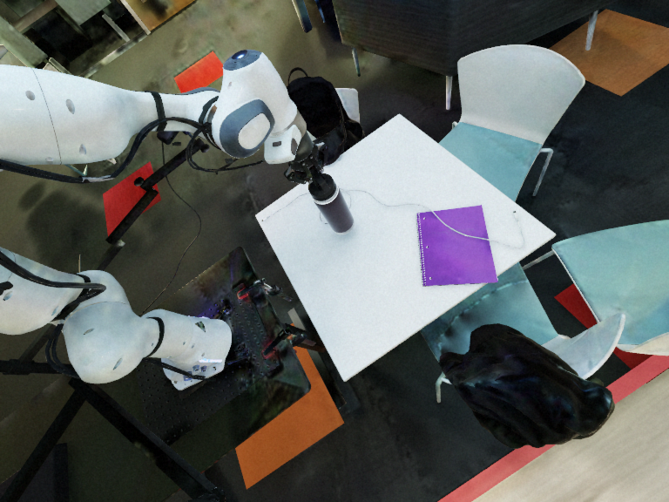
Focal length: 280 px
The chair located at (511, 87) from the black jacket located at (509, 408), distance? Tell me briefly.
My estimate is 124.2 cm.
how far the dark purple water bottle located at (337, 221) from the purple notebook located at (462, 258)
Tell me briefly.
Straight line: 40.1 cm.
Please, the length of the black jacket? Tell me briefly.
My estimate is 39.8 cm.
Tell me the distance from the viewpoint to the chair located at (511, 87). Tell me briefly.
Roughly 118.4 cm from the viewpoint.
